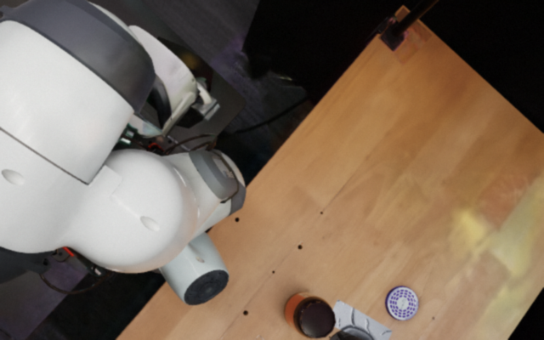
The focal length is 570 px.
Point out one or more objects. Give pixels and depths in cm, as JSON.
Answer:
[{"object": "cylindrical food container", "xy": [317, 317], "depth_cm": 96.4}]

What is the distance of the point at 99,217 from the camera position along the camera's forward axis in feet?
1.384

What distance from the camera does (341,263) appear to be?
1.107 meters

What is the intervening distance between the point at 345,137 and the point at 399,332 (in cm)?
39.4

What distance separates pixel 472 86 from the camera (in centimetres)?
119.7

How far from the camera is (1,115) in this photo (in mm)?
355

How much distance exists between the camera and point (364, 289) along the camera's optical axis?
1.109 m

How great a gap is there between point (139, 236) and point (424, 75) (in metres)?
0.892

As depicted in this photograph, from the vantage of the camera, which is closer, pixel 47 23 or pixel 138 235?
pixel 47 23

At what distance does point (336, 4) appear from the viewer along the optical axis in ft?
4.603

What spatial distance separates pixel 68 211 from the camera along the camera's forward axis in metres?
0.405

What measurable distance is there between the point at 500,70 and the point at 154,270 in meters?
0.832

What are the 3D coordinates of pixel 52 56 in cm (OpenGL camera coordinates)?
(-14.0, 7.2, -36.7)

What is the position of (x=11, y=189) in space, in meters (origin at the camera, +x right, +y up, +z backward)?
(-0.163, -0.012, -0.361)

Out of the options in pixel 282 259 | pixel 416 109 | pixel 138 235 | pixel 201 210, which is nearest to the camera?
pixel 138 235

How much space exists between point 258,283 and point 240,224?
0.115m

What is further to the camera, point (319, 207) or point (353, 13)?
point (353, 13)

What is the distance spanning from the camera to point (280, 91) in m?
2.020
